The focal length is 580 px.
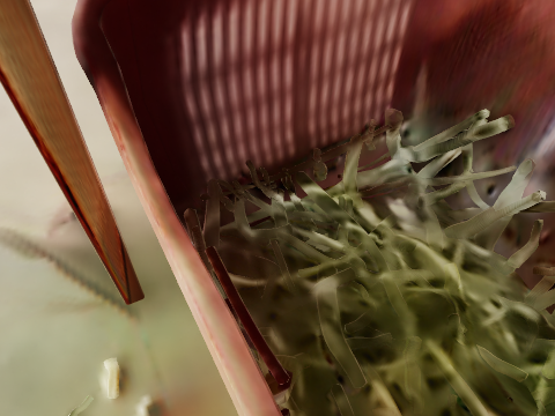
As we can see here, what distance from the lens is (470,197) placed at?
22.66 inches

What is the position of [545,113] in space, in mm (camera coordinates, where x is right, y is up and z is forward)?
(206, 73, 462)

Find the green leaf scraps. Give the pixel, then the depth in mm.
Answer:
(298, 342), 499 mm

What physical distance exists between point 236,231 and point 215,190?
7.1 centimetres

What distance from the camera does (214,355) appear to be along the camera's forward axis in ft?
0.902

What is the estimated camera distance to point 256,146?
0.548m

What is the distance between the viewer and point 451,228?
1.857 feet

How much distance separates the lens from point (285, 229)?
57.8 centimetres

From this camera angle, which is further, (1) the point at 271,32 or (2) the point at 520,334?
(2) the point at 520,334

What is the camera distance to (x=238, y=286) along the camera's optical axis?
550mm

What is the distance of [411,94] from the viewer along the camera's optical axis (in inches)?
23.40

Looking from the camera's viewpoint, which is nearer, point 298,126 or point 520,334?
point 520,334

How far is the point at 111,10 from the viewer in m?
0.369

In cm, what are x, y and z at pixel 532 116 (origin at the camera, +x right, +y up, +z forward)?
(20.2, 7.3, 47.5)

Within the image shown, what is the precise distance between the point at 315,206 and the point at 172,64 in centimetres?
23.2

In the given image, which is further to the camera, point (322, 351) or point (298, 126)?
point (298, 126)

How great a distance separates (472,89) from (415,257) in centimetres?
15.8

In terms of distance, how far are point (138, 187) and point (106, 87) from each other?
65 mm
